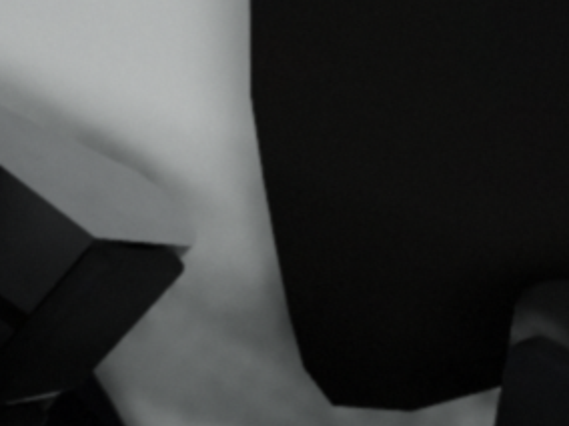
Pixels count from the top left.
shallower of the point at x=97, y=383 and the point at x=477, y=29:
point at x=477, y=29
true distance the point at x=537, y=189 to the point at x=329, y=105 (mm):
26
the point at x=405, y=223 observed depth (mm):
95
